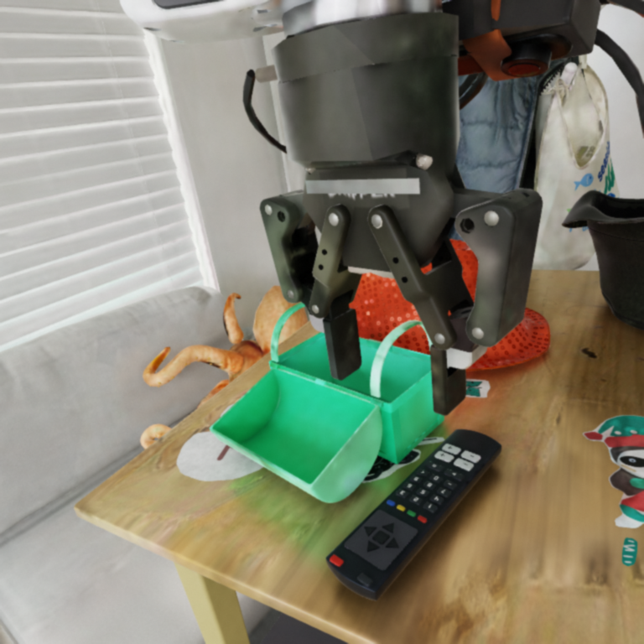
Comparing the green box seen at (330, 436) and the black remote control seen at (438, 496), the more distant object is the green box.
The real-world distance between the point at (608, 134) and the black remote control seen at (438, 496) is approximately seventy-three centimetres.
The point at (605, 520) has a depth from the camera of thirty centimetres.
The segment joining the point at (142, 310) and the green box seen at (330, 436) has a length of one hundred twelve centimetres.
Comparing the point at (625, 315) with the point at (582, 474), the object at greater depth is the point at (625, 315).
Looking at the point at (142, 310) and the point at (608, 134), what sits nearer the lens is the point at (608, 134).
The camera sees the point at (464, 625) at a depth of twenty-five centimetres.
